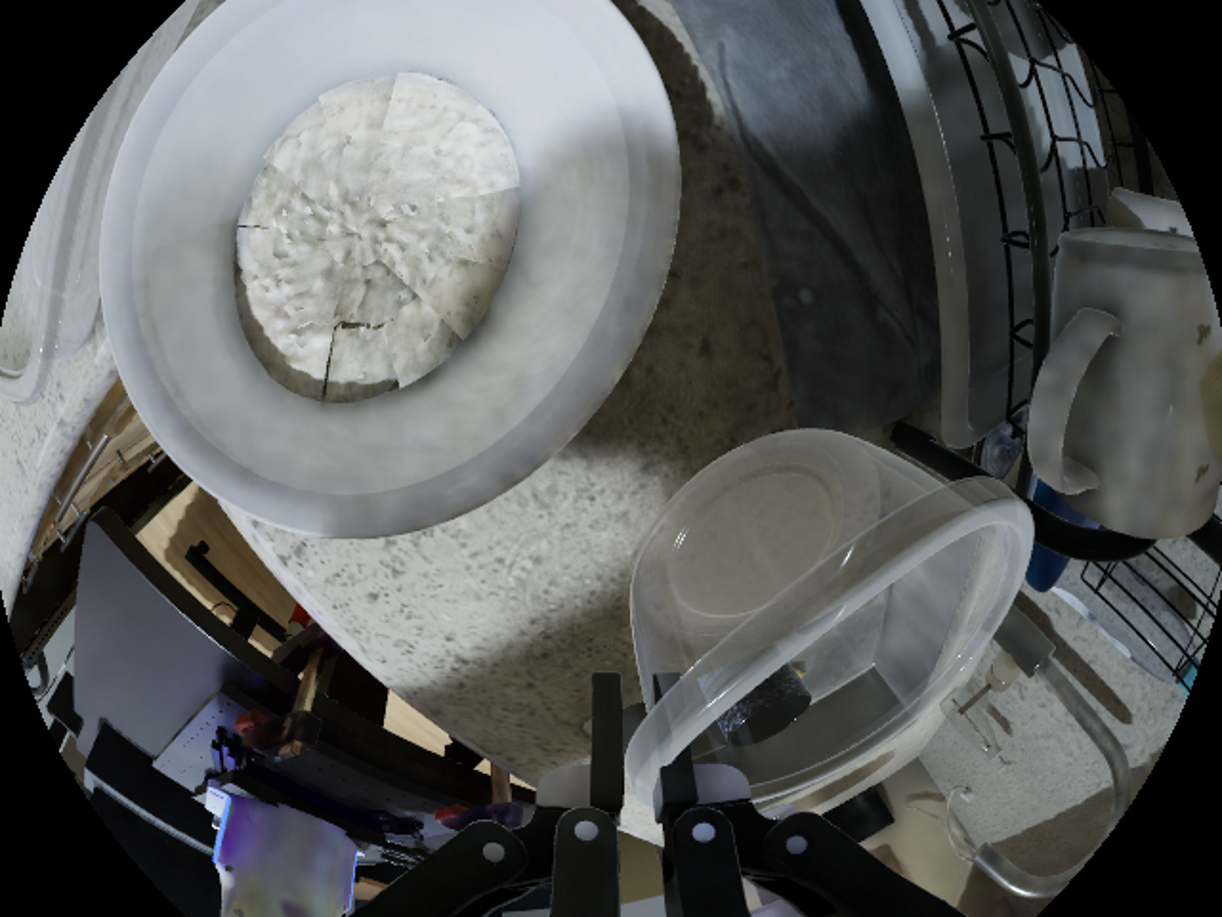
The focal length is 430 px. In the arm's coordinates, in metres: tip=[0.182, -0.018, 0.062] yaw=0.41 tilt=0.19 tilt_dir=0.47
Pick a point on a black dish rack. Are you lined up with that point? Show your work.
Black dish rack: pixel (1053, 530)
Going straight down, the gripper lands at: (591, 520)
Offset right in the picture: about 0.166 m
Offset up in the picture: about 0.033 m, after correcting for the viewing angle (in raw pixels, the point is below the landing spot)
Picture right, in the arm's axes = (cos(yaw), sin(yaw)) = (cos(0.41), sin(0.41)) = (0.917, 0.399)
Picture up, in the arm's axes = (-sin(yaw), cos(yaw)) = (-0.399, 0.917)
Move = offset right * picture right + offset up * picture up = 0.166 * (0.917, 0.399) + 0.033 * (-0.399, 0.917) = (0.139, 0.096) m
Goal = tip + move = (0.182, -0.018) + (0.139, 0.096) = (0.321, 0.078) m
Length of the move = sqrt(0.139^2 + 0.096^2) = 0.169 m
Lined up (within 0.02 m)? 0.169 >= 0.02, so no
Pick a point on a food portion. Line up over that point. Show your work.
Food portion: pixel (275, 197)
Going straight down, the gripper lands at: (591, 520)
Offset right in the picture: about -0.098 m
Offset up in the picture: about 0.138 m
Picture right, in the arm's axes = (cos(yaw), sin(yaw)) = (cos(0.41), sin(0.41)) = (0.917, 0.399)
Picture up, in the arm's axes = (-sin(yaw), cos(yaw)) = (-0.399, 0.917)
Move = offset right * picture right + offset up * picture up = -0.098 * (0.917, 0.399) + 0.138 * (-0.399, 0.917) = (-0.145, 0.087) m
Goal = tip + move = (0.182, -0.018) + (-0.145, 0.087) = (0.037, 0.069) m
Length of the move = sqrt((-0.145)^2 + 0.087^2) = 0.169 m
Already lined up (within 0.02 m)? 0.169 >= 0.02, so no
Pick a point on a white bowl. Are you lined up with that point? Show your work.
White bowl: pixel (159, 297)
Going straight down, the gripper lands at: (591, 520)
Offset right in the picture: about -0.126 m
Offset up in the picture: about 0.116 m
Picture right, in the arm's axes = (cos(yaw), sin(yaw)) = (cos(0.41), sin(0.41)) = (0.917, 0.399)
Picture up, in the arm's axes = (-sin(yaw), cos(yaw)) = (-0.399, 0.917)
Move = offset right * picture right + offset up * picture up = -0.126 * (0.917, 0.399) + 0.116 * (-0.399, 0.917) = (-0.162, 0.056) m
Goal = tip + move = (0.182, -0.018) + (-0.162, 0.056) = (0.020, 0.038) m
Length of the move = sqrt((-0.162)^2 + 0.056^2) = 0.171 m
Lined up (within 0.02 m)? 0.171 >= 0.02, so no
